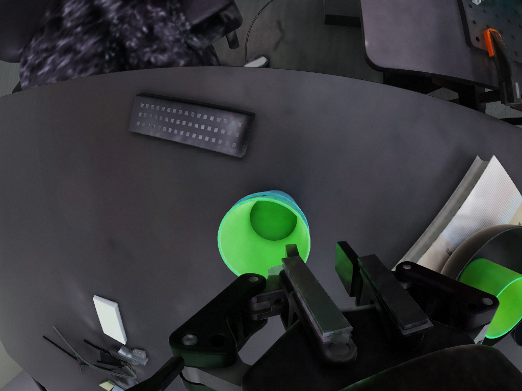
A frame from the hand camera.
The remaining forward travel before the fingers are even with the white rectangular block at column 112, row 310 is 17.2cm.
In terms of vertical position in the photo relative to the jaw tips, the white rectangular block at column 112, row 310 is further down.
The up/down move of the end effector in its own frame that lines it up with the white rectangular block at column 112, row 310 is 20.5cm down.
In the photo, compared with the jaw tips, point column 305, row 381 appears lower.
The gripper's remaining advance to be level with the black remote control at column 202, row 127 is 14.4cm.
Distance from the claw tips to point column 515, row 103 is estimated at 29.9cm.
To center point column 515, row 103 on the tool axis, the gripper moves 25.8cm right and 14.4cm up.
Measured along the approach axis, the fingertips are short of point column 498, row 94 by 7.3cm.
